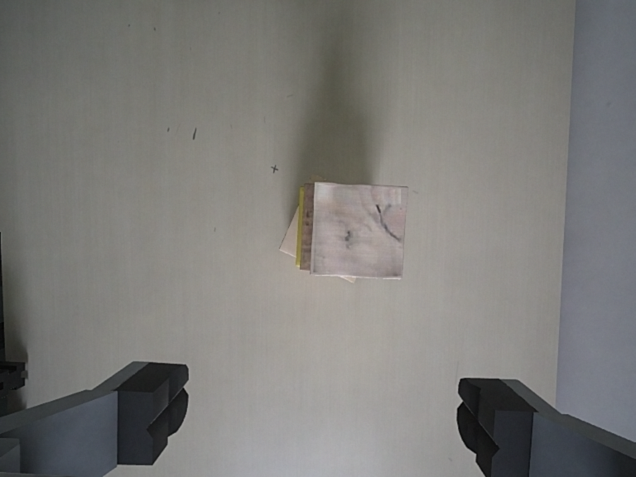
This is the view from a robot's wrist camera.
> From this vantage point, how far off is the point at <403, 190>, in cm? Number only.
12.2
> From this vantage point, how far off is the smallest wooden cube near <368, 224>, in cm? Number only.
12.2
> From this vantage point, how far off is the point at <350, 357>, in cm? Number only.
36.5
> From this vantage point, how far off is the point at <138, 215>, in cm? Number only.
35.4
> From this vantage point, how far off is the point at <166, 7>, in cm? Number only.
34.3
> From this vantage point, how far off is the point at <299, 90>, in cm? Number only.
34.9
